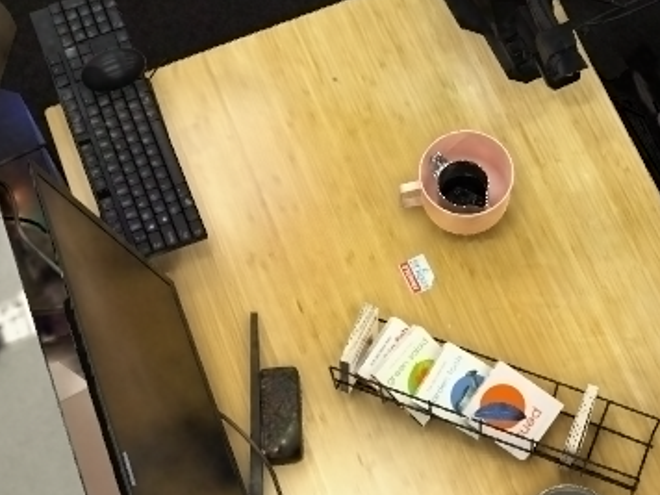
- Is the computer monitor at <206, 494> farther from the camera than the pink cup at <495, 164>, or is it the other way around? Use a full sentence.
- As for the computer monitor at <206, 494> and the pink cup at <495, 164>, the farther away is the pink cup.
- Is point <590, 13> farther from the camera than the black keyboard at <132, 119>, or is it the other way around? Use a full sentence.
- As for point <590, 13> and the black keyboard at <132, 119>, the farther away is point <590, 13>.
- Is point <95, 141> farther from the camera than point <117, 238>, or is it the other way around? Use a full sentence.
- As for point <95, 141> and point <117, 238>, the farther away is point <95, 141>.
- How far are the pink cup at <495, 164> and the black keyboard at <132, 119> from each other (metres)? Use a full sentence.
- The distance from the pink cup at <495, 164> to the black keyboard at <132, 119> is 0.51 meters.
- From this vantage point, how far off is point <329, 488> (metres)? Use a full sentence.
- The z-distance from the camera to point <329, 488> is 1.83 meters.
